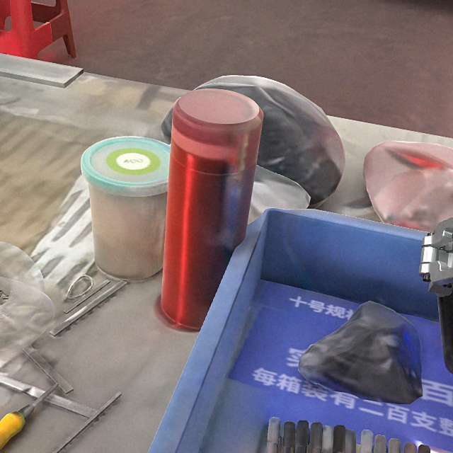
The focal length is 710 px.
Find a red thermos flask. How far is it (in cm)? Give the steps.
Pixel: (200, 229)
Edge pixels: (164, 236), (238, 245)
Size in pixels = sqrt((238 - 164)**2 + (245 - 236)**2) = 75 px
Physical size ~ 5.8 cm
Depth = focal length * physical size / size in pixels = 710 * 5.8 / 75 = 54.9 cm
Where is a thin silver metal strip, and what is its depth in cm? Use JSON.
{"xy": [78, 410], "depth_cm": 49.3}
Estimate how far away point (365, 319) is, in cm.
54.9
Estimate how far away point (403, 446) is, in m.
0.489
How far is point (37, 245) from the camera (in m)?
0.645
